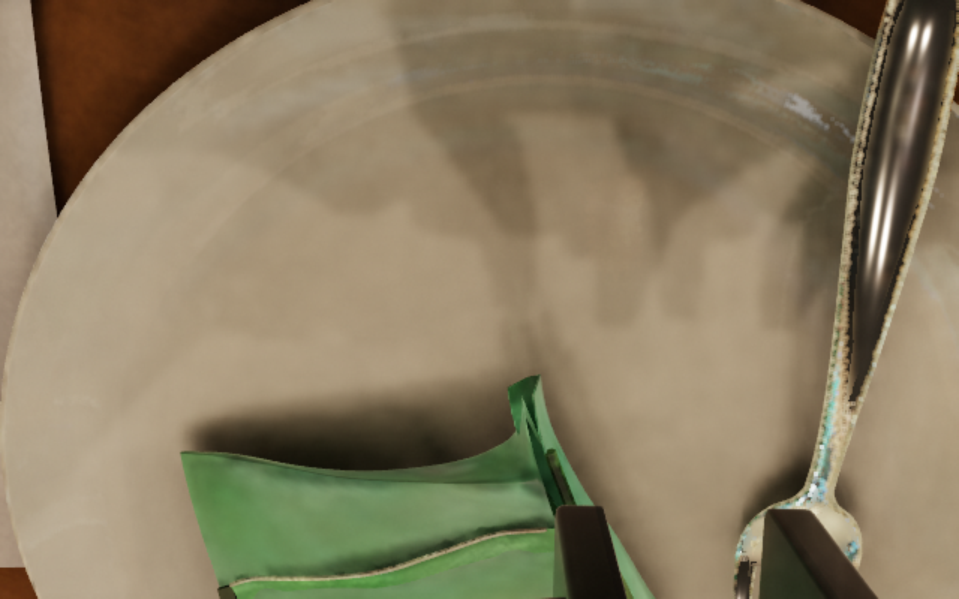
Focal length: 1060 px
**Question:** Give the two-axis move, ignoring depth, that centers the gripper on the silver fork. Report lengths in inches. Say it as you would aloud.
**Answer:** one inch to the right, two inches up

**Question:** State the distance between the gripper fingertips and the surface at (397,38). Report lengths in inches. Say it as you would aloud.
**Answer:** four inches

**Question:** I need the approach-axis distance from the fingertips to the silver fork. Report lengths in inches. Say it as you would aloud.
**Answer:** one inch

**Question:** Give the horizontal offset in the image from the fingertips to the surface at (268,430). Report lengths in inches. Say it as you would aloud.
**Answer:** three inches to the left

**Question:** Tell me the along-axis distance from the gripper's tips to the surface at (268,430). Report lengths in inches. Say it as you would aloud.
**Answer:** three inches

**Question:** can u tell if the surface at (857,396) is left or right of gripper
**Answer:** right

